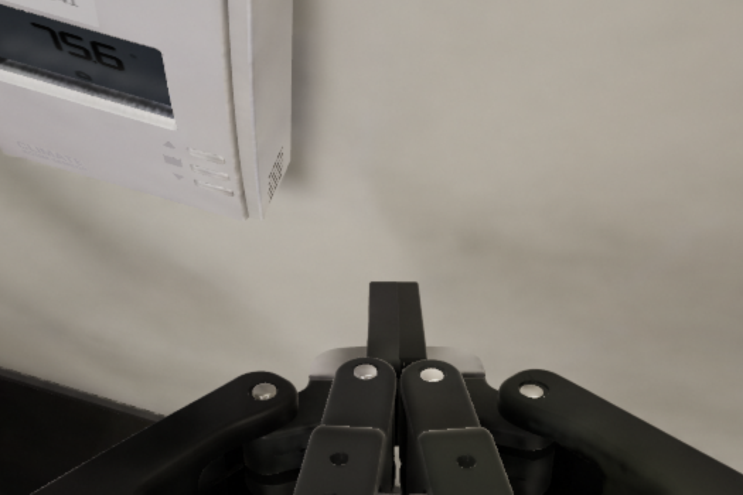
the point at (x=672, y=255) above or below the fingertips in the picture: above
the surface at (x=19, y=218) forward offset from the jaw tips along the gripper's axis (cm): 19
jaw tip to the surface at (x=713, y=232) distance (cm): 9
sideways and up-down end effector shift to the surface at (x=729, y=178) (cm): 8 right and 3 up
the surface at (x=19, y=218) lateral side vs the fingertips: left
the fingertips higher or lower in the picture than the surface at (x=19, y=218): lower
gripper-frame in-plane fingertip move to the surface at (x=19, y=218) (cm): 18 left and 5 down
